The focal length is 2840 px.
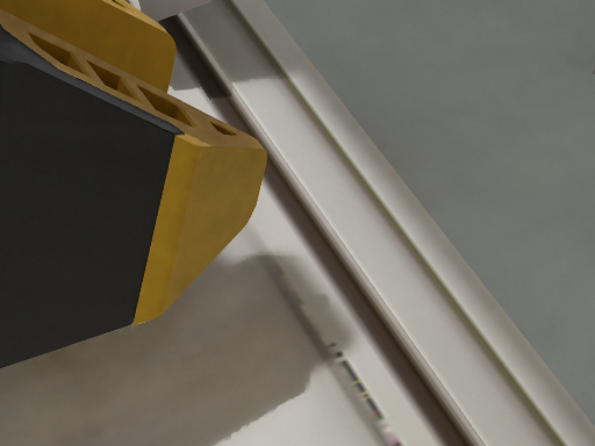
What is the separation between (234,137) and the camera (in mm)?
499

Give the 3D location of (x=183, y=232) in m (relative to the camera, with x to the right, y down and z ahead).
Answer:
(-0.019, 0.002, 0.484)

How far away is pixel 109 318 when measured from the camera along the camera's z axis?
0.485 metres

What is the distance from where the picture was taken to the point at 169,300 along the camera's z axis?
1.607ft

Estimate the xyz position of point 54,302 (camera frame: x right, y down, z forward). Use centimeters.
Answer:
(-4.1, 1.3, 47.9)

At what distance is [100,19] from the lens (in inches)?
21.24

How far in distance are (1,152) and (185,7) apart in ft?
0.478

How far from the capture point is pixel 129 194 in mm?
476

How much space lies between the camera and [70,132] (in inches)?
18.34

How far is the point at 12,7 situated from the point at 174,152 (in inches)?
2.78

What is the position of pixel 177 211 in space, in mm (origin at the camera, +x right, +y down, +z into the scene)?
(-20, -2, 481)

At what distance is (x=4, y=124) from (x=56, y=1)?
0.078 m

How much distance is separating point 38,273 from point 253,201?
2.04 inches

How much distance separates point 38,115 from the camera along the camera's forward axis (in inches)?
18.19

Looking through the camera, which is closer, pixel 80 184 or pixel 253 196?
pixel 80 184

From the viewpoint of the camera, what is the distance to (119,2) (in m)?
0.547

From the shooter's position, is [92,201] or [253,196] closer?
[92,201]

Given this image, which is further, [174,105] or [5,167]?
[174,105]

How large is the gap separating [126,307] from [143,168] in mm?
26

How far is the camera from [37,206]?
46.9 centimetres
